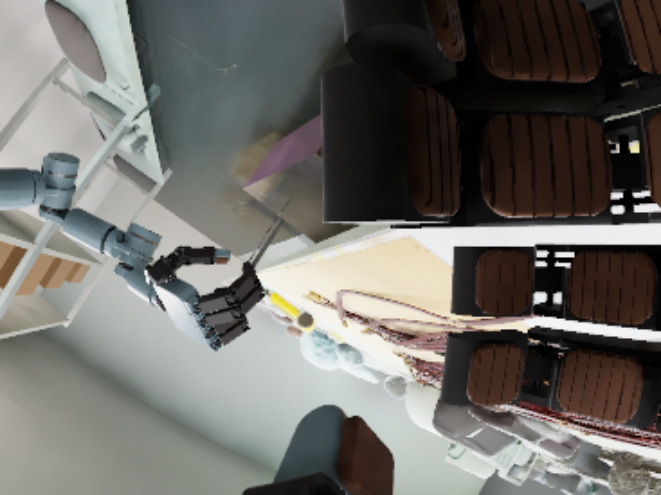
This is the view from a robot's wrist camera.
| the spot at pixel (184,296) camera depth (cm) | 54.5 |
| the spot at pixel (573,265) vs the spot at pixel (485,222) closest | spot at pixel (485,222) |
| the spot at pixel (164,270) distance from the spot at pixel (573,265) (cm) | 55.8 |
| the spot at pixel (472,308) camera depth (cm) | 10.7 |
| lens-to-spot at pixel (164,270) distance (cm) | 56.0 |
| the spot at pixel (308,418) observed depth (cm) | 8.8 |
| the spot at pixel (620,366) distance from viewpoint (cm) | 8.0 |
